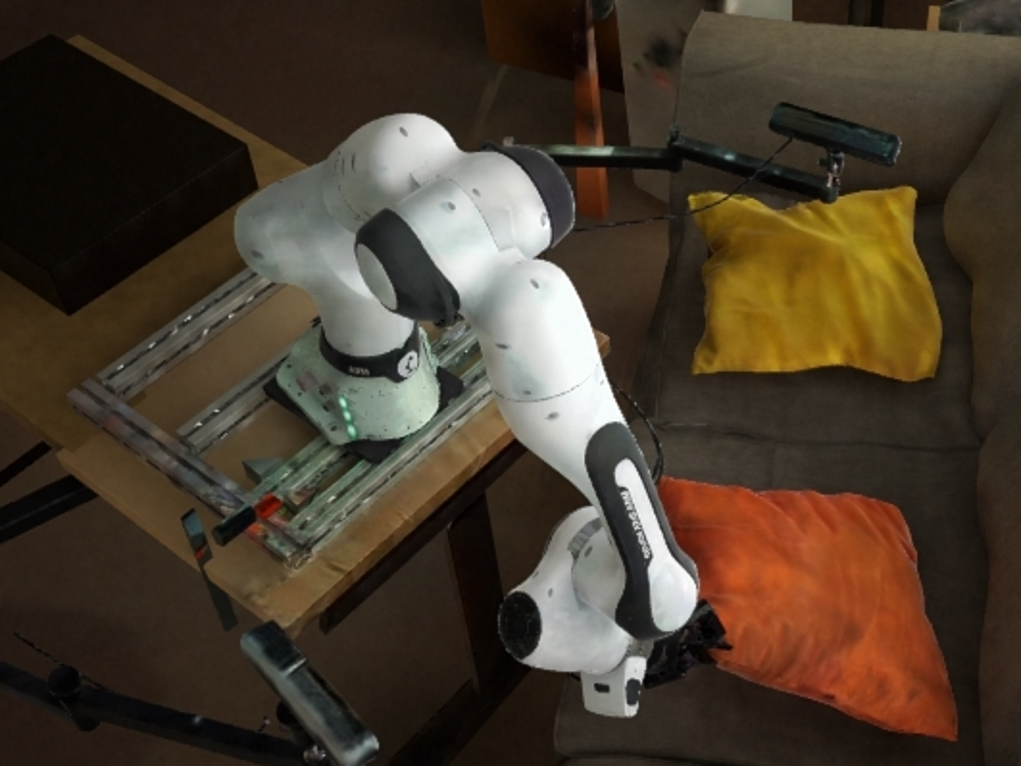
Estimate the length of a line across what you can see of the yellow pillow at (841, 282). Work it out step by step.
Physical span ≈ 37.7 cm
Edges: (703, 281), (930, 284)
Span in the image = √((930 - 703)² + (284 - 281)²) = 227 px
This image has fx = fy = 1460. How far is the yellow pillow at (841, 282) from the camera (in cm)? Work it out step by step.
Depth = focal length · physical span / span in the image = 1460 · 37.7 / 227 = 242.5 cm
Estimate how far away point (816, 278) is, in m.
2.35
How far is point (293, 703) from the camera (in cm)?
126.3
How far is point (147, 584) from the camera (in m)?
2.76
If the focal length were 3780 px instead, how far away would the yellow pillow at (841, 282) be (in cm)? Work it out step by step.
Depth = focal length · physical span / span in the image = 3780 · 37.7 / 227 = 627.8 cm
